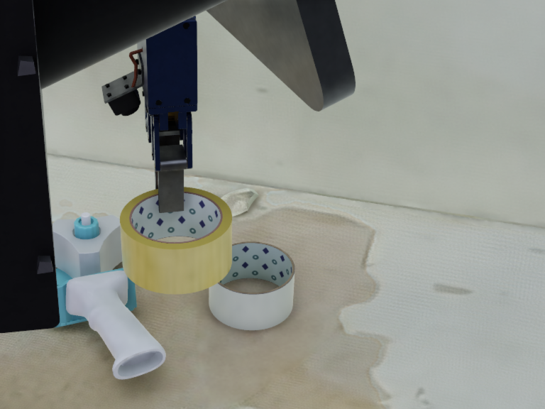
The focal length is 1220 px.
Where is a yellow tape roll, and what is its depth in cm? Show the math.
Pixel: (149, 260)
Edges: (121, 244), (231, 237)
Size in pixels = √((231 - 121)² + (244 - 237)²) = 110 px
Physical size ≈ 9.4 cm
Distance = focal length × physical size / size in pixels = 1220 × 9.4 / 110 = 104.3 cm
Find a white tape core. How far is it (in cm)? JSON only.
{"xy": [249, 254], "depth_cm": 118.6}
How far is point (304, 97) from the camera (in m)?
0.511
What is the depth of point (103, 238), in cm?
116.6
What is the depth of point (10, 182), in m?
0.446
